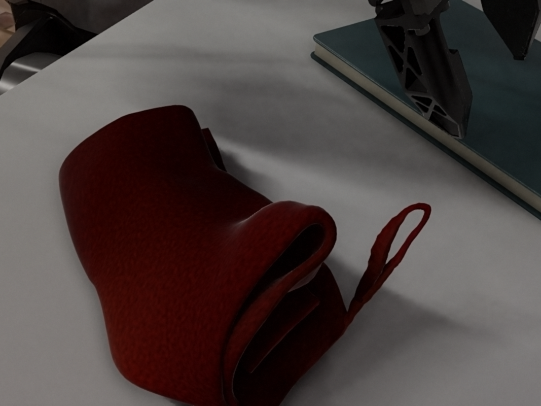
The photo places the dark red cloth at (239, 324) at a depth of 15.9 cm.
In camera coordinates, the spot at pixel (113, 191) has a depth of 20.9 cm.
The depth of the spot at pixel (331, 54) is 34.4 cm.
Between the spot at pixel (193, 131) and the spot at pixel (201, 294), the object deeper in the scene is the spot at pixel (193, 131).
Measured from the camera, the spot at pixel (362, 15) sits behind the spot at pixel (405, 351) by 20.4 cm.
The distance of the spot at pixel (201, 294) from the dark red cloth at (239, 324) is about 1.8 cm.
